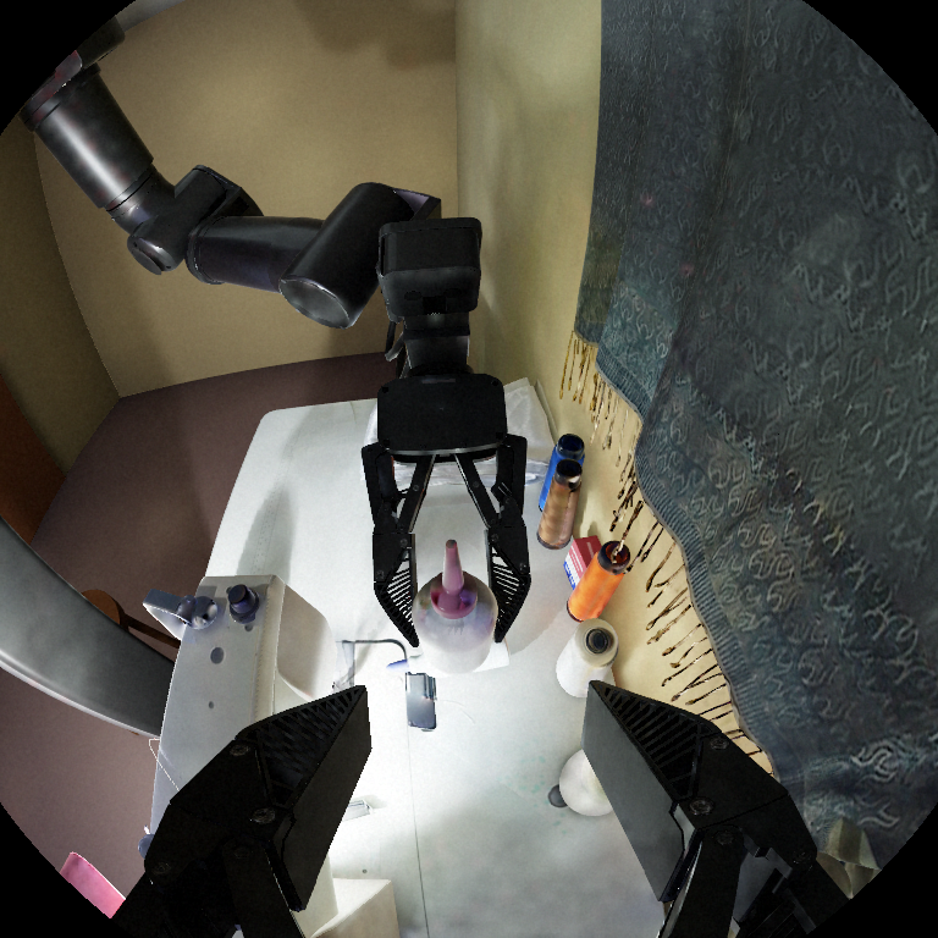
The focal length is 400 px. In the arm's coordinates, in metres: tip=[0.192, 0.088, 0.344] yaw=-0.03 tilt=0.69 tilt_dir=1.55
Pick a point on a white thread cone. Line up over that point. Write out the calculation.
White thread cone: at (574, 669)
Where the gripper would land: (473, 755)
Error right in the image: about 0.096 m
Error up in the image: about 0.074 m
Image right, in the arm's axes = (cos(yaw), sin(yaw)) = (cos(-0.03), sin(-0.03)) = (1.000, -0.030)
Image up, in the arm's axes = (-sin(yaw), cos(yaw)) = (0.030, 1.000)
Move = error right * image right + error up * image up = 0.096 * (1.000, -0.030) + 0.074 * (0.030, 1.000) = (0.098, 0.071) m
Target = tip + move = (0.192, 0.088) + (0.098, 0.071) = (0.290, 0.159) m
Length of the move = sqrt(0.098^2 + 0.071^2) = 0.121 m
Lined up to begin with (within 0.02 m)? 0.121 >= 0.02, so no
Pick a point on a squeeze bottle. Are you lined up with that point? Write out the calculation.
Squeeze bottle: at (439, 646)
Where the gripper would land: (473, 755)
Error right in the image: about -0.019 m
Error up in the image: about 0.044 m
Image right, in the arm's axes = (cos(yaw), sin(yaw)) = (cos(-0.03), sin(-0.03)) = (1.000, -0.030)
Image up, in the arm's axes = (-sin(yaw), cos(yaw)) = (0.030, 1.000)
Move = error right * image right + error up * image up = -0.019 * (1.000, -0.030) + 0.044 * (0.030, 1.000) = (-0.018, 0.045) m
Target = tip + move = (0.192, 0.088) + (-0.018, 0.045) = (0.174, 0.133) m
Length of the move = sqrt((-0.018)^2 + 0.045^2) = 0.048 m
Lined up (within 0.02 m)? 0.048 >= 0.02, so no
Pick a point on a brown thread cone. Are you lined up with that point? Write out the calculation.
Brown thread cone: at (555, 518)
Where the gripper would land: (473, 755)
Error right in the image: about 0.100 m
Error up in the image: about 0.264 m
Image right, in the arm's axes = (cos(yaw), sin(yaw)) = (cos(-0.03), sin(-0.03)) = (1.000, -0.030)
Image up, in the arm's axes = (-sin(yaw), cos(yaw)) = (0.030, 1.000)
Move = error right * image right + error up * image up = 0.100 * (1.000, -0.030) + 0.264 * (0.030, 1.000) = (0.108, 0.261) m
Target = tip + move = (0.192, 0.088) + (0.108, 0.261) = (0.300, 0.349) m
Length of the move = sqrt(0.108^2 + 0.261^2) = 0.282 m
Lined up (within 0.02 m)? 0.282 >= 0.02, so no
